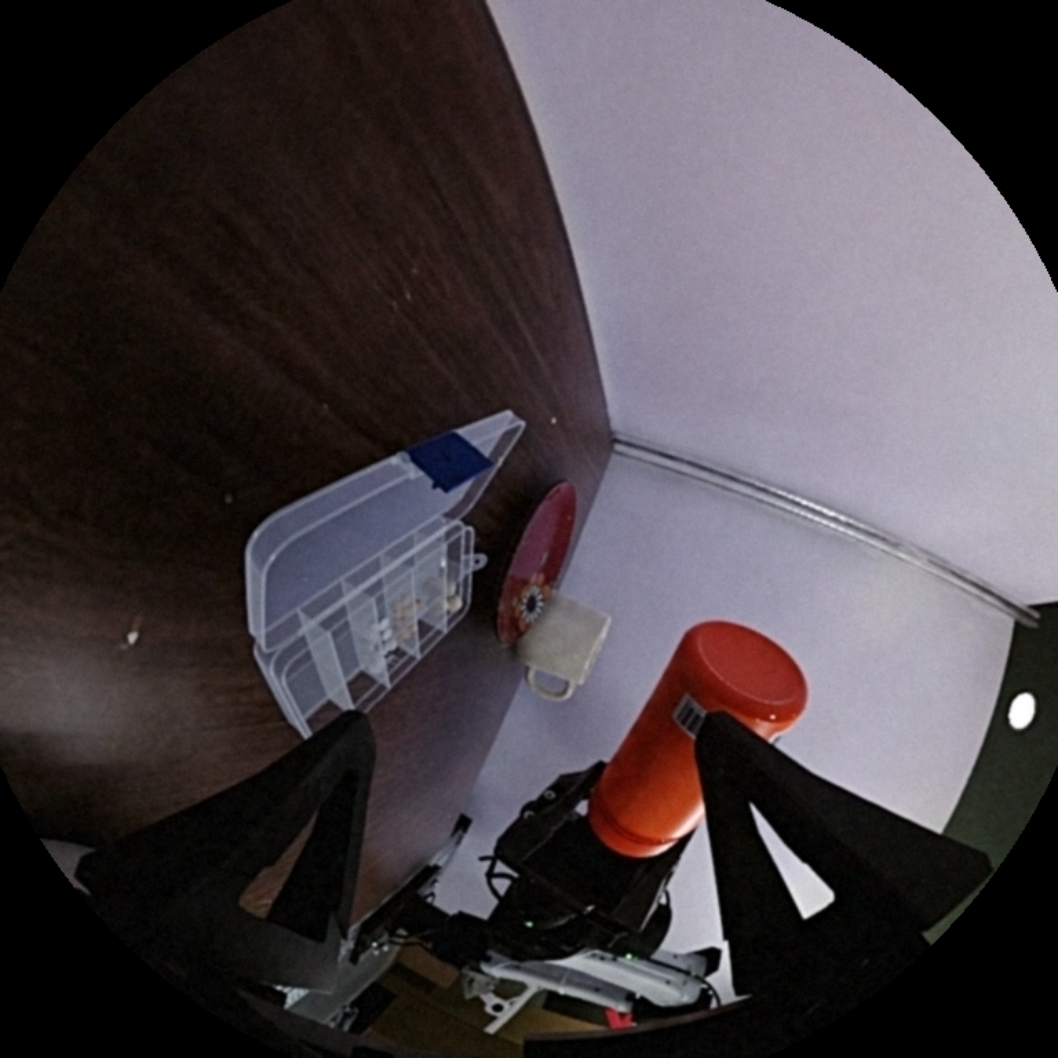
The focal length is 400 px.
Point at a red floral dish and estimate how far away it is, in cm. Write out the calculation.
Position in the image: (542, 528)
Edges: (500, 644), (566, 479)
Size in pixels = sqrt((566 - 500)^2 + (644 - 479)^2) = 178 px
Real size ≈ 15.2 cm
Distance from the camera = focal length * real size / size in pixels = 400 * 15.2 / 178 = 34.2 cm
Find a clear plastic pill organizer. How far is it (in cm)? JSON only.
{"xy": [318, 646], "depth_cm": 14.3}
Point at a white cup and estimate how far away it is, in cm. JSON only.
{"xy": [569, 628], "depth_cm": 42.9}
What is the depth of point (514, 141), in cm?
13.7
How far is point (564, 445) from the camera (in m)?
0.369
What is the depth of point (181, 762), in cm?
9.1
